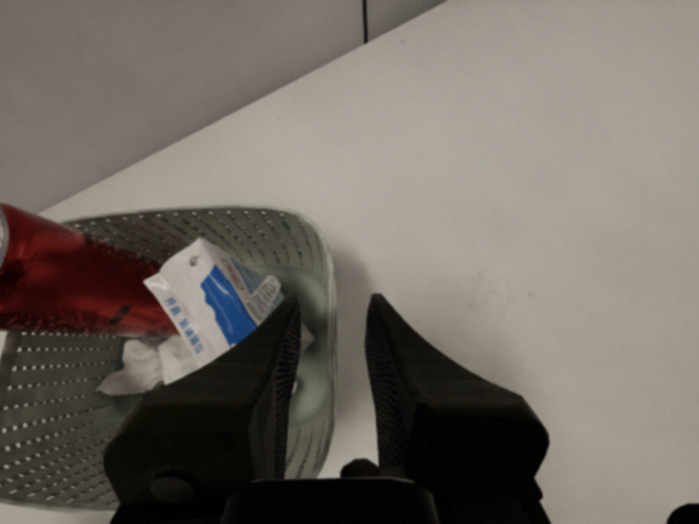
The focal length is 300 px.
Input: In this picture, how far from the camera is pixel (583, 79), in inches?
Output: approx. 11.0 inches
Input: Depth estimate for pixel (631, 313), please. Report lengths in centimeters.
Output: approx. 22.3 centimeters
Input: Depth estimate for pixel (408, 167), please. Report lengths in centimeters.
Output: approx. 27.3 centimeters
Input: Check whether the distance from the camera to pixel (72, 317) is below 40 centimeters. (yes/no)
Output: yes
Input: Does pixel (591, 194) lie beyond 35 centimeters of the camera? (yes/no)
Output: no
